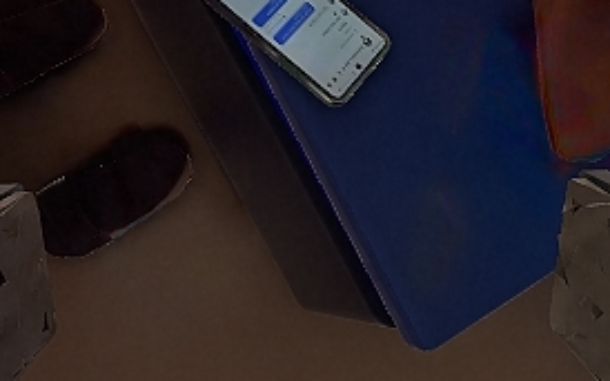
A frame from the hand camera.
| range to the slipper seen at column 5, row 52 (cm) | 72.1 |
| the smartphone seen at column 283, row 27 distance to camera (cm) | 40.4 |
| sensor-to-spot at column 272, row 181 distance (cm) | 55.4 |
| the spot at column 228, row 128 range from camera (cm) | 61.5 |
